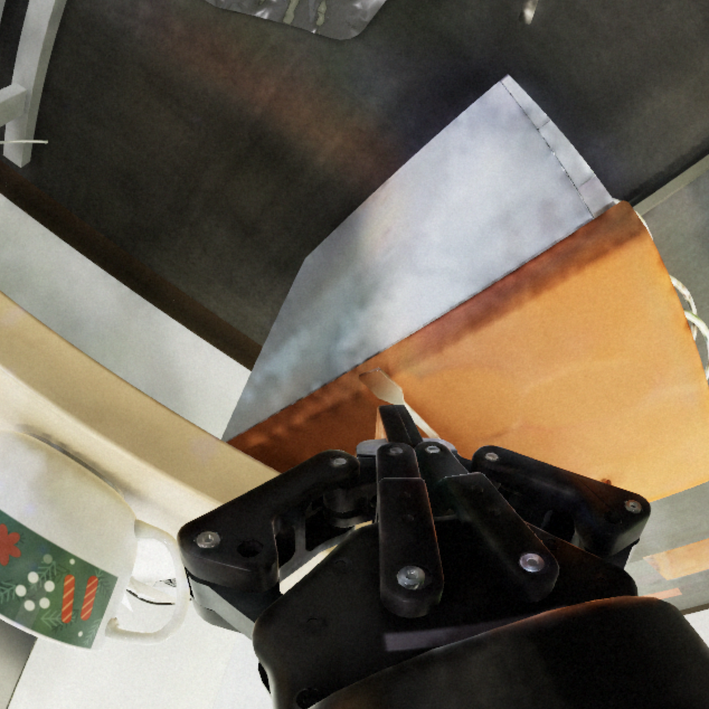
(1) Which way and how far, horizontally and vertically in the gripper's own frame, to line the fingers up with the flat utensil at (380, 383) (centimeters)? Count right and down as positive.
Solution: [1.9, 3.2]
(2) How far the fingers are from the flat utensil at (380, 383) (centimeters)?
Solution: 14.9
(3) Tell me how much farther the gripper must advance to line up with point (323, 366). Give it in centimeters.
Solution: 26.3
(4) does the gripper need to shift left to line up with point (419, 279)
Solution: No.
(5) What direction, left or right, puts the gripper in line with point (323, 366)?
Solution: left
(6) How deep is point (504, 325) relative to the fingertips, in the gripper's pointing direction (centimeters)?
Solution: 8.7
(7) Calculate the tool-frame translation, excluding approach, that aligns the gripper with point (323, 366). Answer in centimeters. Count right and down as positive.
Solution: [-2.4, 5.6]
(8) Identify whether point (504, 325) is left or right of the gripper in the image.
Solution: right
